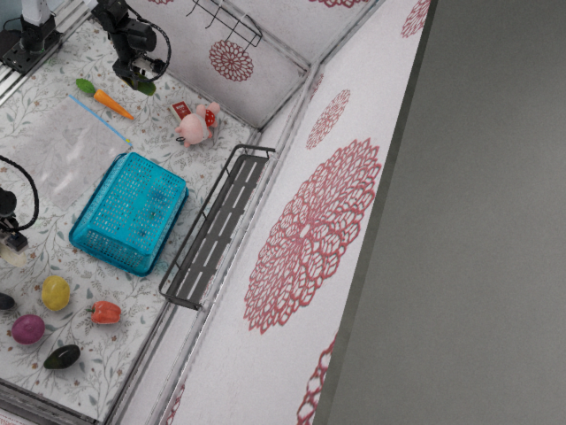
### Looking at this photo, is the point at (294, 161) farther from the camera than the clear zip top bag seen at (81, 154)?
nope

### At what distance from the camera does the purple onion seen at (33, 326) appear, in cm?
112.1 cm

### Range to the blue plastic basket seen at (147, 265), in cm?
132.6 cm

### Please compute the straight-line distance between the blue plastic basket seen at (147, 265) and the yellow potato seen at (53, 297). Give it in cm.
26.3 cm

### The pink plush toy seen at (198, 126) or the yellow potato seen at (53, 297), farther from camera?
the pink plush toy

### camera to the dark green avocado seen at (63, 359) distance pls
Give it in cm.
112.9 cm

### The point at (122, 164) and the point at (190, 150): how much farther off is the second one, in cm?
25.2 cm

